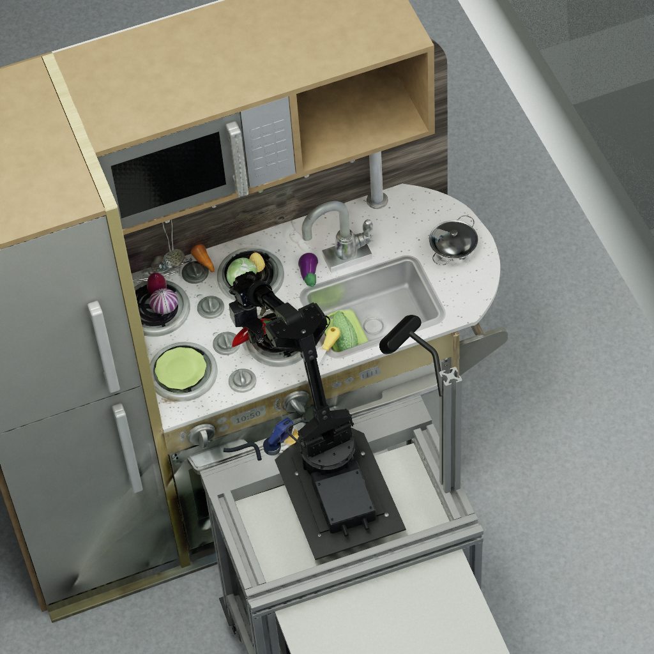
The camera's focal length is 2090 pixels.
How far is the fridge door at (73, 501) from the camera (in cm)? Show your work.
Real size ≈ 29.3 cm
Opposite edges: (18, 519), (160, 473)
Size in pixels = √((160 - 18)² + (519 - 473)²) = 149 px
Distance from the camera = focal length × real size / size in pixels = 2090 × 29.3 / 149 = 411.0 cm
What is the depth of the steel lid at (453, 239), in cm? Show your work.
Real size ≈ 9.0 cm
Opposite edges: (431, 239), (476, 239)
Size in pixels = 476 - 431 = 45 px
Distance from the camera = focal length × real size / size in pixels = 2090 × 9.0 / 45 = 418.0 cm
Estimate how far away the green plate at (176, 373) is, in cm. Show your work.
Real size ≈ 9.8 cm
Opposite edges: (157, 377), (203, 358)
Size in pixels = √((203 - 157)² + (377 - 358)²) = 50 px
Distance from the camera = focal length × real size / size in pixels = 2090 × 9.8 / 50 = 409.6 cm
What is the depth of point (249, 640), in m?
4.163
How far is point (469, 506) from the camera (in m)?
3.874
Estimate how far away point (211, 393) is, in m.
4.083
